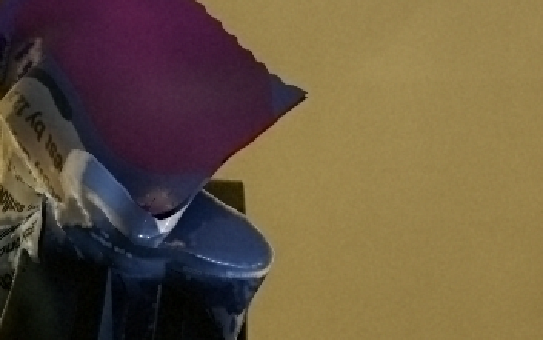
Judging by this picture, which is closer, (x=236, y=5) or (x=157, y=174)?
(x=157, y=174)

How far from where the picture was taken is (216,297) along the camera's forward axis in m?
0.083

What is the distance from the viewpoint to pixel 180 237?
0.076m

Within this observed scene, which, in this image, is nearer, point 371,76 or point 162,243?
point 162,243

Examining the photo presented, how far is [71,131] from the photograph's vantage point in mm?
82

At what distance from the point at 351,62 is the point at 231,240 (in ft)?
0.329

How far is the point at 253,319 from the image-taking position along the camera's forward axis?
0.632 ft

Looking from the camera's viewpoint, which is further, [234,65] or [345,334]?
[345,334]

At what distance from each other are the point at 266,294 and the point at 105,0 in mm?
106

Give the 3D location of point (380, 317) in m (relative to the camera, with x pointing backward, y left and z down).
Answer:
(-0.195, -0.017, 0.023)

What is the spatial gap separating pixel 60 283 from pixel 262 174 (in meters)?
0.096

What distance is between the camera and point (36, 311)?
0.274 ft

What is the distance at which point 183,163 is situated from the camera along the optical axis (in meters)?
0.077

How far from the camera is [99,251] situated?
0.277 feet

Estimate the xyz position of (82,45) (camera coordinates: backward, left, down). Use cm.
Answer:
(-8.8, 1.4, -0.9)

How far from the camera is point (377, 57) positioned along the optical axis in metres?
0.175
